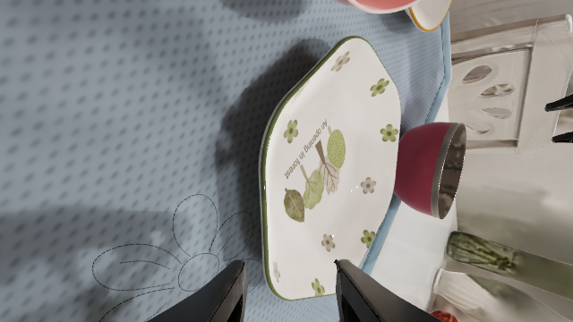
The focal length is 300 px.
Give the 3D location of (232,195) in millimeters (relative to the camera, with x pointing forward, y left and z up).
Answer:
(182, 33, -21)

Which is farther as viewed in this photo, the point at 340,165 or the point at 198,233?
the point at 340,165

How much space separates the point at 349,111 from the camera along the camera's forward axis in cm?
25.8

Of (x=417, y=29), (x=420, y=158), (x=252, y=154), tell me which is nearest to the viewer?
(x=252, y=154)

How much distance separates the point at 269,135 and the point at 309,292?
12.6 cm

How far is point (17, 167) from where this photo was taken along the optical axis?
0.10 meters

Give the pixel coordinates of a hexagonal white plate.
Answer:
[336,211]

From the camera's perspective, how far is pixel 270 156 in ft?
0.61

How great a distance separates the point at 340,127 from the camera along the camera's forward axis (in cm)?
25.6

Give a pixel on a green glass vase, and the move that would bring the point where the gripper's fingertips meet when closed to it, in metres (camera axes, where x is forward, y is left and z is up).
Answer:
(467, 254), offset (0.694, -0.491, -0.211)

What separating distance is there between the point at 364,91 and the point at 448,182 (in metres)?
0.24

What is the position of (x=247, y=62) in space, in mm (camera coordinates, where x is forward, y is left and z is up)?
(172, 22, 57)

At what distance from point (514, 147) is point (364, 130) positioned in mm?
670

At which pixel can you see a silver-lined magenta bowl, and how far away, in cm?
(431, 143), 33.1 cm

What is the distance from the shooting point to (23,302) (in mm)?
112

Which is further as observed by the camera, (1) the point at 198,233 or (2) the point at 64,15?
(1) the point at 198,233

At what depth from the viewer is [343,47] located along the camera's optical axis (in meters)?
0.19

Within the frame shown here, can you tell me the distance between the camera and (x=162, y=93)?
0.14 metres

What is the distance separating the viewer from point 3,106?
0.10m

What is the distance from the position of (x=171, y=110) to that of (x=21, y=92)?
0.177ft
